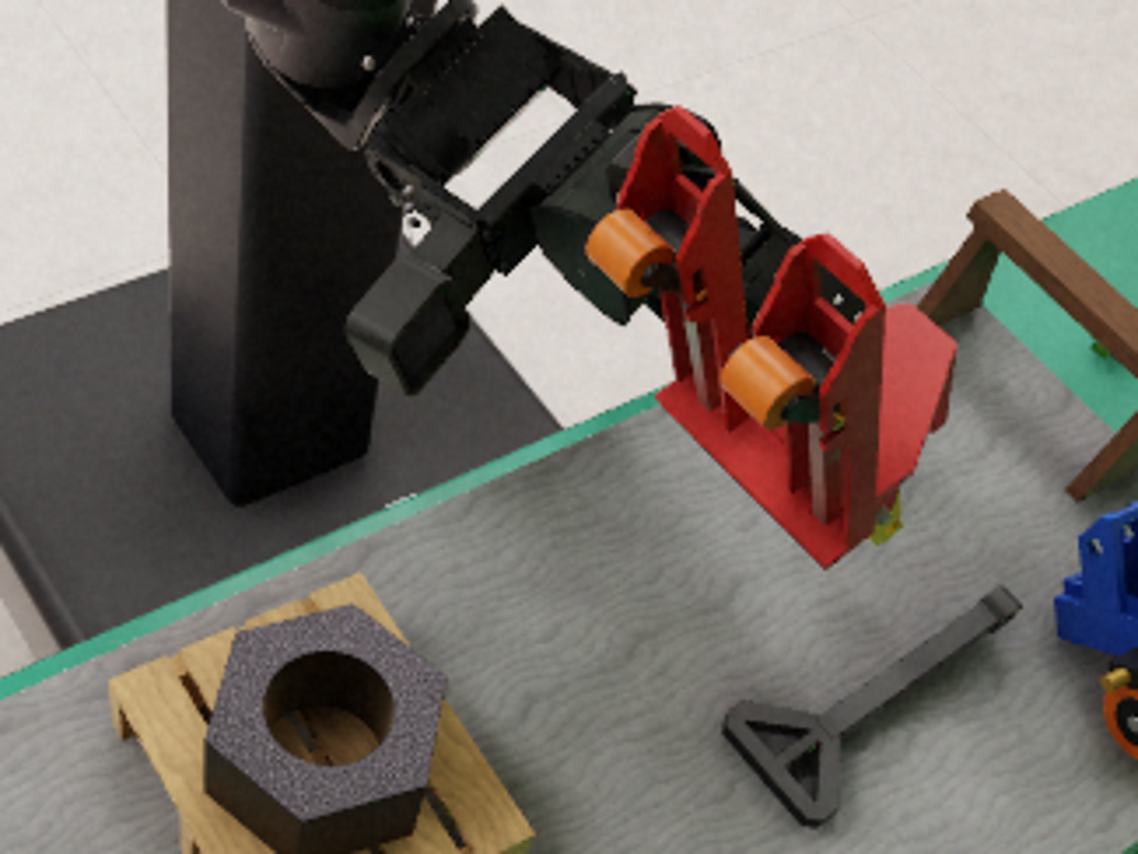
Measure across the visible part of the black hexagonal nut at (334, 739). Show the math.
Real size ≈ 8.4 cm
Edges: (214, 709), (430, 763)
Apparent size = √((430 − 214)² + (763 − 709)²) = 223 px
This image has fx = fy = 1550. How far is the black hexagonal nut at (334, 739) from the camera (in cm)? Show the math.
Depth = focal length × real size / apparent size = 1550 × 8.4 / 223 = 58.4 cm
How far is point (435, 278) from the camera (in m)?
0.688
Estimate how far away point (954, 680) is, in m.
0.743
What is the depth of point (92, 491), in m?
1.506
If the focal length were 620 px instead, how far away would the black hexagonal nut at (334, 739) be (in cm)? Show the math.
Depth = focal length × real size / apparent size = 620 × 8.4 / 223 = 23.4 cm
